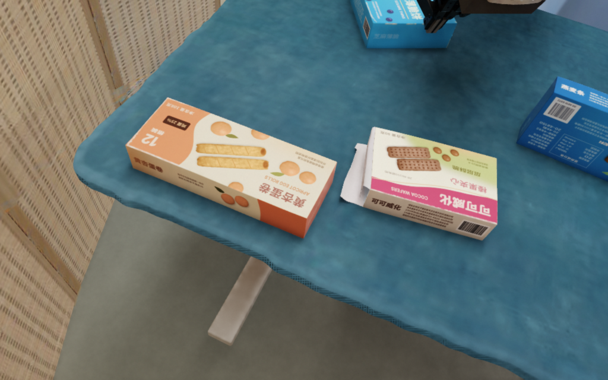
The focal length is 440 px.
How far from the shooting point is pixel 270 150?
1.721 ft

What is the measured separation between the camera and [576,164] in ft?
2.026

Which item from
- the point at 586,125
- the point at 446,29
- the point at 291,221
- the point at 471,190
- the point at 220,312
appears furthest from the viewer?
the point at 220,312

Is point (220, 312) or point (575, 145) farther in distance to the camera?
point (220, 312)

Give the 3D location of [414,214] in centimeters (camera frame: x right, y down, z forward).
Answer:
(13.1, 2.9, 52.9)

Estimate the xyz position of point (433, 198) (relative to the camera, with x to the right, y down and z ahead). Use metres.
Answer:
(0.150, 0.010, 0.515)

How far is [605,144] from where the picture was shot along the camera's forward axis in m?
0.577

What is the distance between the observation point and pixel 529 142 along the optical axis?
0.626 metres

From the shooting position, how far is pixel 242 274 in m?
1.242

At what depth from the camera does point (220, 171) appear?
0.499 m

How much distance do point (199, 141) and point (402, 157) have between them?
246 millimetres

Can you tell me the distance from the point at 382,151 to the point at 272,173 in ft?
0.470

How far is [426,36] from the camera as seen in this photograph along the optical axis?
2.376 ft

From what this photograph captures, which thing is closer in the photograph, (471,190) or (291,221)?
(291,221)

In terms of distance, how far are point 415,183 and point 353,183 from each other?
0.078m

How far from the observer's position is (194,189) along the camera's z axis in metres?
0.525

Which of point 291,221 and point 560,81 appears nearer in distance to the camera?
point 291,221

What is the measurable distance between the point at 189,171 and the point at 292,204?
12.2 centimetres

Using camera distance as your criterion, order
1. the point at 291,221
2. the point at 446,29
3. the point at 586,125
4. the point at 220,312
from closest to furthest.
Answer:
the point at 291,221 → the point at 586,125 → the point at 446,29 → the point at 220,312

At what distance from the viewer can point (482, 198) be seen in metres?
0.524

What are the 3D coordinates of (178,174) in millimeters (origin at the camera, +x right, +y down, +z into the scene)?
(-145, -18, 511)

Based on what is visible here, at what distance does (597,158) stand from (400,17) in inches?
13.83

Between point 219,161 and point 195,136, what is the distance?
0.049 m
